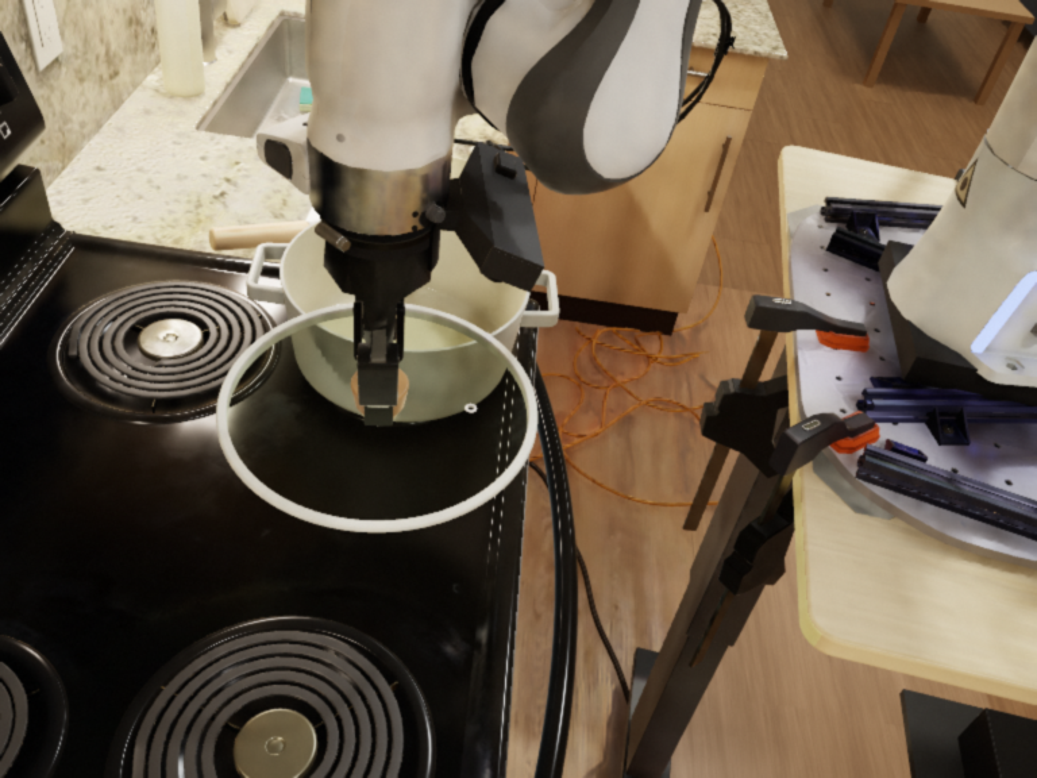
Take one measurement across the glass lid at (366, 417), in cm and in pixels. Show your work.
Real size ≈ 24.4 cm
Opposite edges: (216, 417), (537, 417)
Size in the image = 537 - 216 = 321 px
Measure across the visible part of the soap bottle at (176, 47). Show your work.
Real size ≈ 6.6 cm
Opposite edges: (159, 50), (202, 45)
Size in the image = √((202 - 159)² + (50 - 45)²) = 43 px
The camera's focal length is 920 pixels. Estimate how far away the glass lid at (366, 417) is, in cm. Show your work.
Depth = focal length · real size / size in the image = 920 · 24.4 / 321 = 69.9 cm
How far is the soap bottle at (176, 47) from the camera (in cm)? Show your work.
Depth = focal length · real size / size in the image = 920 · 6.6 / 43 = 141.2 cm
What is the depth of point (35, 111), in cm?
96.1
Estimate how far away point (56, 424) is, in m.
0.86
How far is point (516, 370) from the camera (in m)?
0.76
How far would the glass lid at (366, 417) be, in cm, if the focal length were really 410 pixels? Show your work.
Depth = focal length · real size / size in the image = 410 · 24.4 / 321 = 31.2 cm
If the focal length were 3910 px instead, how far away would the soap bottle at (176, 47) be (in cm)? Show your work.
Depth = focal length · real size / size in the image = 3910 · 6.6 / 43 = 600.1 cm
